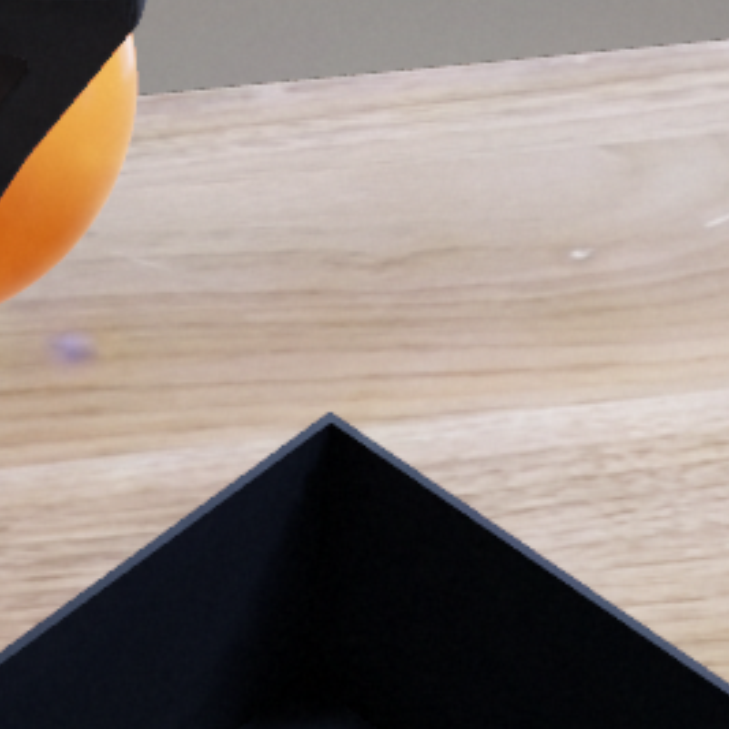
Q1. Camera-to-point (x=211, y=9) range? Reply in plain English.
A1. I'd say 227.8 centimetres.

Q2. Checking: how far is point (x=533, y=572) from point (x=454, y=506)? Reply in plain English.
A2. 1.8 centimetres

Q3. hey which is further back, point (x=290, y=285) or point (x=454, y=506)
Reply in plain English.
A3. Point (x=290, y=285) sits farther back.

Q4. Could you check if point (x=378, y=288) is closer to the camera than 60 centimetres?
A4. Nope.

Q5. What's the spatial distance between point (x=378, y=288) and point (x=203, y=681)? Reply in plain English.
A5. 14.5 centimetres or so.

Q6. Work out how far point (x=397, y=348) is from the camera's viewpoint. Reply in plain English.
A6. 82.4 centimetres from the camera.

Q7. Give the depth of point (x=203, y=681) relative to the camera. Reply in plain English.
A7. About 71.5 centimetres.

